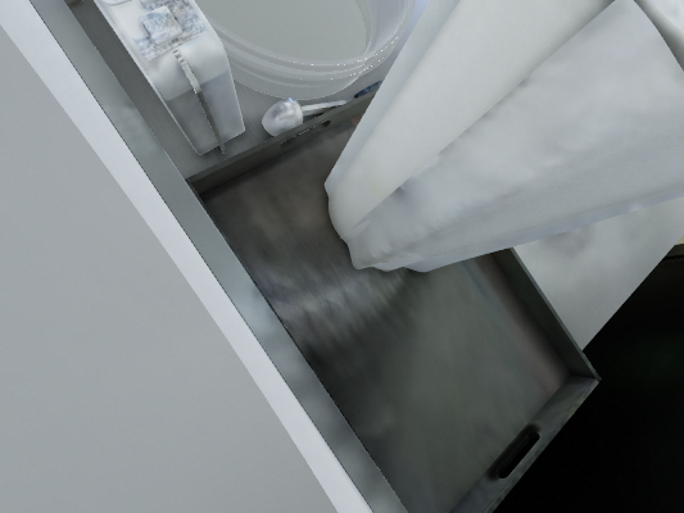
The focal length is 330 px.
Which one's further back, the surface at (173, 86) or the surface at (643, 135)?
The surface at (173, 86).
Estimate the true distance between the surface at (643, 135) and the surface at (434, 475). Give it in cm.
34.5 cm.
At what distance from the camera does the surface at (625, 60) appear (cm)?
9.3 cm.
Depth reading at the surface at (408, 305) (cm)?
35.7 cm.
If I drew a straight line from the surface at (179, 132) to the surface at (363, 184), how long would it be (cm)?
20.8 cm.
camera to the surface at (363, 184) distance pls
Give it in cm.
25.2 cm.
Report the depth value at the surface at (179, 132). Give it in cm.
32.8 cm.
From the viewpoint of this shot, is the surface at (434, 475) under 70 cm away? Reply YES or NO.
YES.
